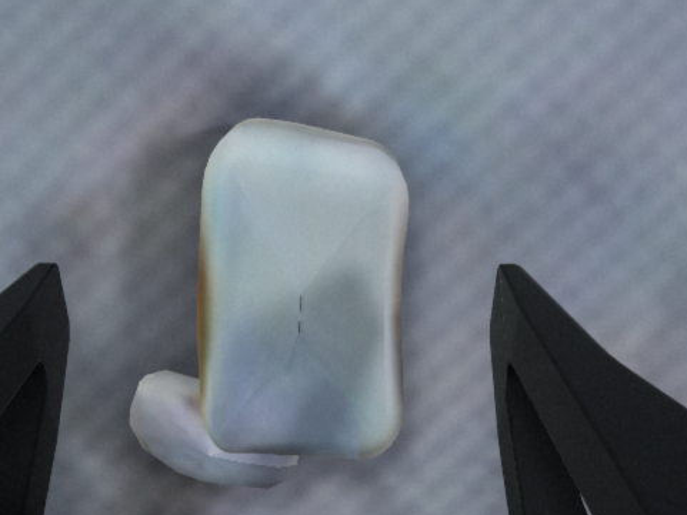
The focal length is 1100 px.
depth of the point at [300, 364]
19.1 centimeters
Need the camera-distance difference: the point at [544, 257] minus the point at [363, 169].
3.2 centimeters
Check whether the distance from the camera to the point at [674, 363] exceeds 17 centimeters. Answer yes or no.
Yes
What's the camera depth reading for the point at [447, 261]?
21.9 centimeters
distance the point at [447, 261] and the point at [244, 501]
6.5 centimeters
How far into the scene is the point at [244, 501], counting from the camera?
22.7 centimeters
